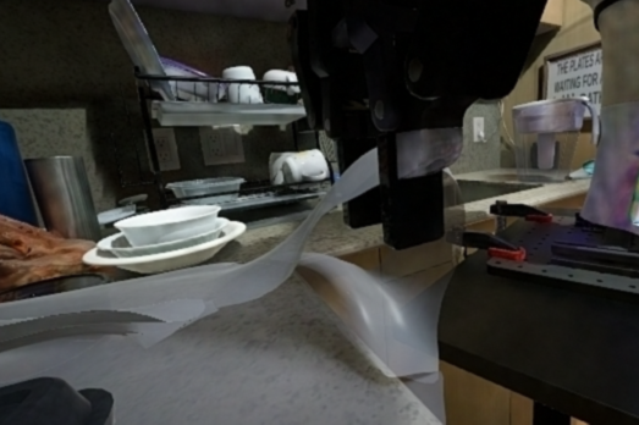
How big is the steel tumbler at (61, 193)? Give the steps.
Actual size ≈ 14.4 cm
Endpoints: (53, 157), (72, 239)
Size in the image = √((72 − 53)² + (239 − 157)²) = 84 px
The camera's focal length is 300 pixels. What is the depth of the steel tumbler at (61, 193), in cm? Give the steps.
Depth = focal length × actual size / size in the image = 300 × 14.4 / 84 = 51.4 cm
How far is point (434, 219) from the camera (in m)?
0.10
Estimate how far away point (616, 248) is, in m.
0.34
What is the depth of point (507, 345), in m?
0.25
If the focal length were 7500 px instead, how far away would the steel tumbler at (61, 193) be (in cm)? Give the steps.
Depth = focal length × actual size / size in the image = 7500 × 14.4 / 84 = 1285.7 cm
